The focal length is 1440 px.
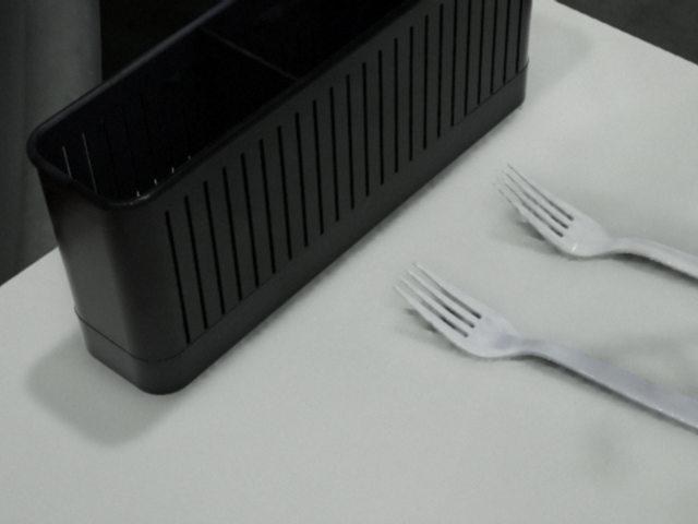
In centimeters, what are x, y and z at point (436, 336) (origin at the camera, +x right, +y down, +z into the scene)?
(3.7, 3.1, 60.5)

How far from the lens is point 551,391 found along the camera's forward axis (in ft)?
1.903

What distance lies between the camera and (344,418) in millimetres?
577

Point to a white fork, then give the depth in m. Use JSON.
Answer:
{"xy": [588, 237], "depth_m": 0.637}

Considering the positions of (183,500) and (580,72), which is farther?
(580,72)

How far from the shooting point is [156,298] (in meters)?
0.549

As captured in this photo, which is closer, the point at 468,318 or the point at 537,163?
the point at 468,318

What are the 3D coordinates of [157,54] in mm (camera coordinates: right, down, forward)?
(-75, -82, 569)

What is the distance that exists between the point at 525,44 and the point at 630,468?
0.226 metres

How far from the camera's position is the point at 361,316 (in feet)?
2.020

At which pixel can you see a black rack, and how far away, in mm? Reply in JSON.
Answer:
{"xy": [265, 107], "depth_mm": 542}

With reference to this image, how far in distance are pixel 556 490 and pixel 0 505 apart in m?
0.213

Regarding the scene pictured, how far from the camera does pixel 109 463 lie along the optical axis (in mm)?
568

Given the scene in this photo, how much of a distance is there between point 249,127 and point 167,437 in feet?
0.428

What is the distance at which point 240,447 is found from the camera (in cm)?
57.0

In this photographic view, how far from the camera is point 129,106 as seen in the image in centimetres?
57.0

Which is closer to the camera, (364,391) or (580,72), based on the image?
(364,391)

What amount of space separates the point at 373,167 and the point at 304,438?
0.416 ft

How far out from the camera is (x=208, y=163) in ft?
1.745
